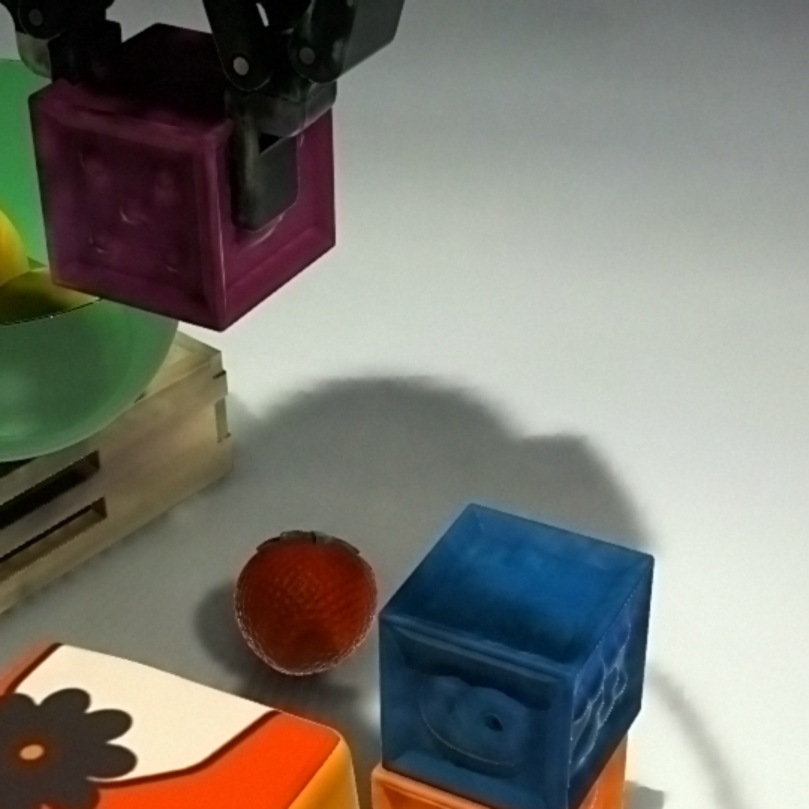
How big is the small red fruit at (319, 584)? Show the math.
Actual size: about 4.7 cm
Endpoints: (253, 651), (356, 548)
Apparent size = sqrt((356 - 253)^2 + (651 - 548)^2) = 146 px
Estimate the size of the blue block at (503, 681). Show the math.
Actual size: about 7.6 cm
Endpoints: (469, 800), (549, 526)
Apparent size = sqrt((549 - 469)^2 + (800 - 526)^2) = 285 px
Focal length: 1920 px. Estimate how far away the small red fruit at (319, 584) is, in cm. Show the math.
Distance = focal length * actual size / apparent size = 1920 * 4.7 / 146 = 61.8 cm
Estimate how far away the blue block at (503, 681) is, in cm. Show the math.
Distance = focal length * actual size / apparent size = 1920 * 7.6 / 285 = 51.2 cm
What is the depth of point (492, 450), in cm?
73.1
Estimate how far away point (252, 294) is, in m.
0.483
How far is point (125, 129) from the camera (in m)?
0.455
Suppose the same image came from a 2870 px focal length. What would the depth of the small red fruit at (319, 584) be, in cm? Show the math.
Distance = focal length * actual size / apparent size = 2870 * 4.7 / 146 = 92.4 cm
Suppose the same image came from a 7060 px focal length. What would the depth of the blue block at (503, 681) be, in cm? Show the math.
Distance = focal length * actual size / apparent size = 7060 * 7.6 / 285 = 188.3 cm
